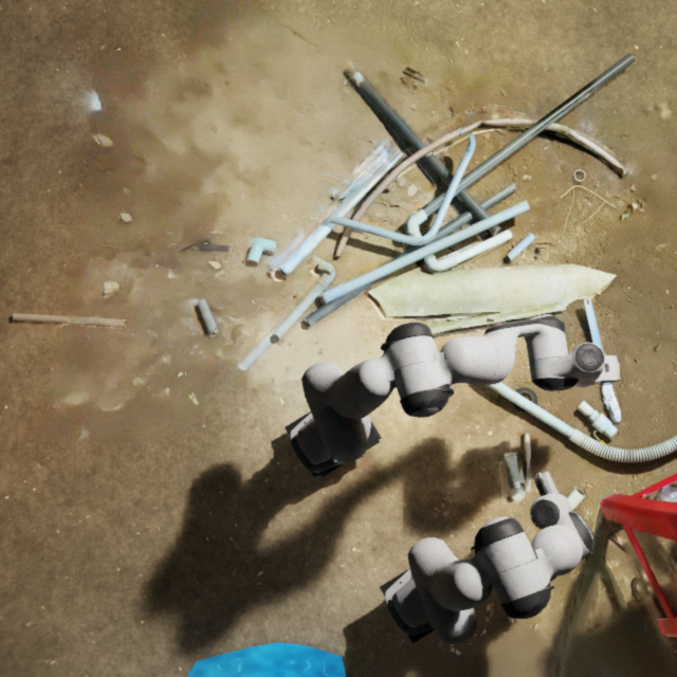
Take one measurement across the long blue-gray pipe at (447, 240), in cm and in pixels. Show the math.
Real size ≈ 64.2 cm
Edges: (322, 298), (528, 204)
Apparent size = sqrt((528 - 322)^2 + (298 - 204)^2) = 226 px
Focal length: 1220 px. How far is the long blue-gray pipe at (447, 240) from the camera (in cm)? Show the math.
Distance from the camera = focal length * real size / apparent size = 1220 * 64.2 / 226 = 346.6 cm
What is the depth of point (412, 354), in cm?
271.3
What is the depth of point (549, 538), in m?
2.627
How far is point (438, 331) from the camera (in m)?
3.463
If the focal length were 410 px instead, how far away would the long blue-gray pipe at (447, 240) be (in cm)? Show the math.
Distance from the camera = focal length * real size / apparent size = 410 * 64.2 / 226 = 116.5 cm
